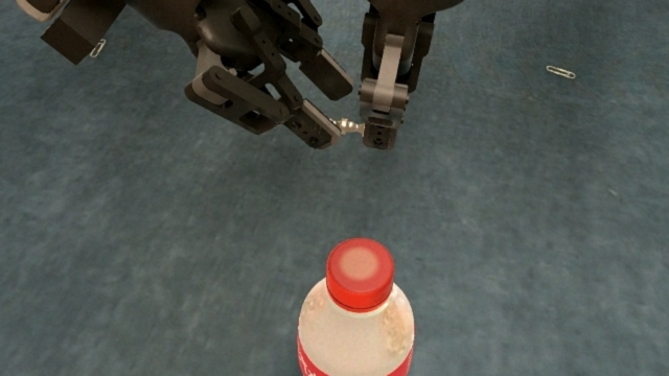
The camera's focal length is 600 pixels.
Compare the point at (175, 12) with the point at (303, 130): which one is closer to the camera? Answer in a sentence.
Answer: The point at (175, 12) is nearer the lens.
If you measured straight from the point at (286, 85) to the point at (200, 84) with a ruler, what would you get? Give it in mm. Tell me briefly.
Answer: Around 61 mm, point to point.
What's the camera's distance to the point at (343, 292)? Give it in mm. Tell me briefly.
Answer: 258 mm from the camera.
how far between the point at (343, 292) and the point at (379, 302)
Give it in mm. Tell me briefly.
Answer: Estimated: 19 mm.
distance the point at (303, 130) and the point at (175, 12)
Give it in mm. Tell me briefly.
Answer: Straight line: 107 mm.
How far back from the lens is the point at (404, 32)? Give it in mm. Tell me briefly.
Answer: Roughly 310 mm.
Estimate how far from the lens the point at (379, 302) is. Give it in mm. Answer in a sentence.
Answer: The camera is 266 mm from the point at (379, 302).
I'm checking: the point at (200, 84) further than 100 mm from the camera? Return a boolean.
Answer: true
